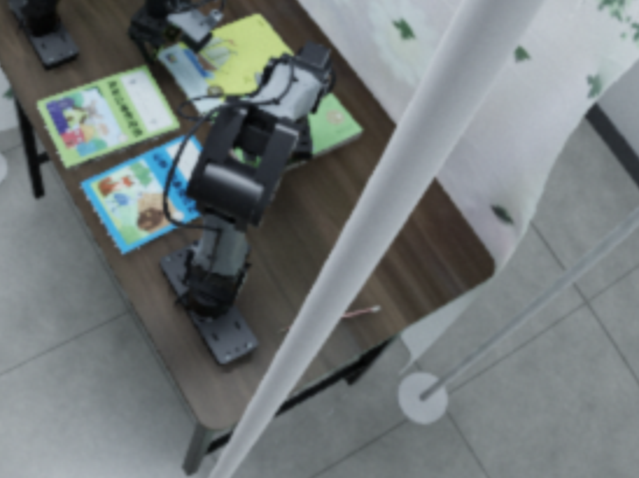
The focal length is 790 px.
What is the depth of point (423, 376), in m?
2.03
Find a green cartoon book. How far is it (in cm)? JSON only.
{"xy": [110, 120], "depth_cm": 134.8}
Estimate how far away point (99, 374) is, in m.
1.95
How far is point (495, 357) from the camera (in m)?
2.09
